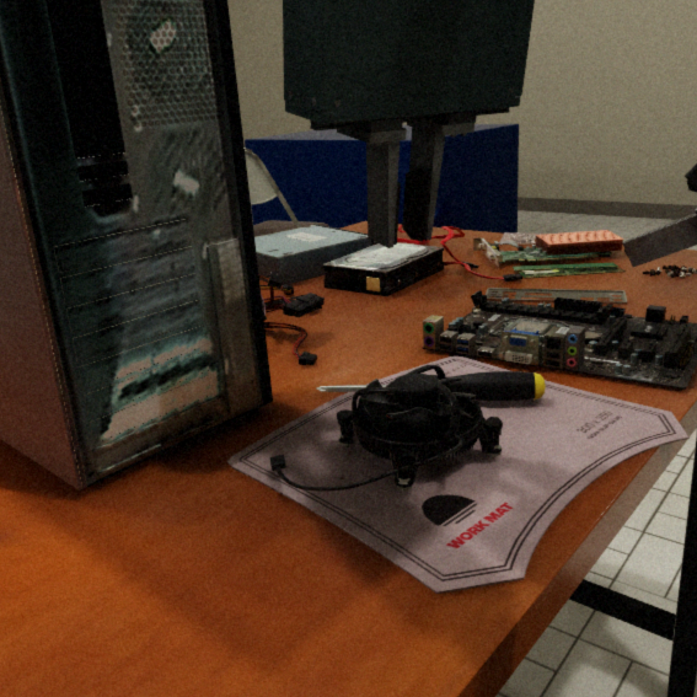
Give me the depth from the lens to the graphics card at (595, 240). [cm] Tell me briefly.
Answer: About 101.0 centimetres from the camera.
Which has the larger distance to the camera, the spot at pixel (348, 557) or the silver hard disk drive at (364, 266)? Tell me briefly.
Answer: The silver hard disk drive at (364, 266) lies farther out.
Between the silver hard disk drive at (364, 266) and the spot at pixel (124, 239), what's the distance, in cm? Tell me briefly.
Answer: Close to 47.2 centimetres.
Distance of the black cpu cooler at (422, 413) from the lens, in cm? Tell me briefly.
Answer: About 48.5 centimetres.
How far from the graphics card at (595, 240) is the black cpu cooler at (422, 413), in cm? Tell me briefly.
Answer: That's roughly 63.4 centimetres.
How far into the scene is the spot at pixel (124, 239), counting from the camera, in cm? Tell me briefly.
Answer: 48.2 centimetres from the camera.
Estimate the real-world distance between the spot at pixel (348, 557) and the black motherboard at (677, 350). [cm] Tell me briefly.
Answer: 37.8 centimetres or so.
